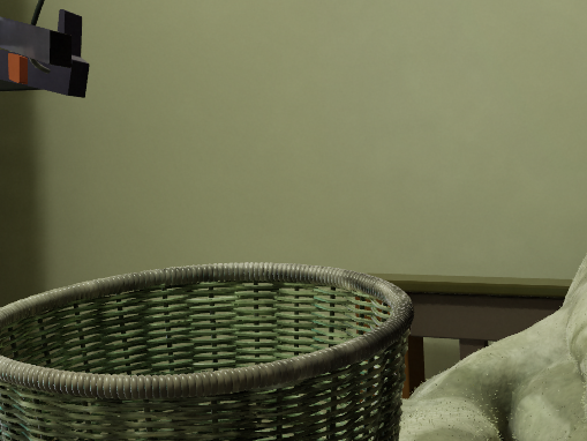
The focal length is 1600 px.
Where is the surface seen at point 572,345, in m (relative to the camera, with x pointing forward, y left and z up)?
(1.594, -0.278, -0.124)

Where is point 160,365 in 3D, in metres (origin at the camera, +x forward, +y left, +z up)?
(1.092, 0.090, -0.098)

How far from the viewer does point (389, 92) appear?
2152mm

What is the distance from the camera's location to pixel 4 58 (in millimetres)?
1622

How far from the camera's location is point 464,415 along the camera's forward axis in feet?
4.940

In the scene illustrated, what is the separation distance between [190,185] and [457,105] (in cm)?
46.6

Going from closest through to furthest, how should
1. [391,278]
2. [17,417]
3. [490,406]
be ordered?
[17,417] < [490,406] < [391,278]

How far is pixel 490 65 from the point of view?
81.12 inches

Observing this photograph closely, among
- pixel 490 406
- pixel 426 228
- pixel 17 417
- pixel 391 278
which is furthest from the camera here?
pixel 426 228

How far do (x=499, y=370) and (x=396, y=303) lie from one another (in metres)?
0.713

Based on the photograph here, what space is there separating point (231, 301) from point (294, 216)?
1.168 metres

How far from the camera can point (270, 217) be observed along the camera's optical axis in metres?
2.285

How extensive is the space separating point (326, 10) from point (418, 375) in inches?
20.82

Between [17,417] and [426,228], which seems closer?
[17,417]

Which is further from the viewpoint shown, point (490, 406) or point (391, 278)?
point (391, 278)

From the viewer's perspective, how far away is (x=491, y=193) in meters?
2.078

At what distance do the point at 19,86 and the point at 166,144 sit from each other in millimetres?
680

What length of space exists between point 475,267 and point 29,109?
82.4 centimetres

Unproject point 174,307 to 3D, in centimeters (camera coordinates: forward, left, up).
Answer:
(109.4, 8.1, -5.9)

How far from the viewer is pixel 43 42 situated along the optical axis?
1.311 meters

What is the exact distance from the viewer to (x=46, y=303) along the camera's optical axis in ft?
3.427

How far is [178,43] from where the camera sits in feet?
7.714
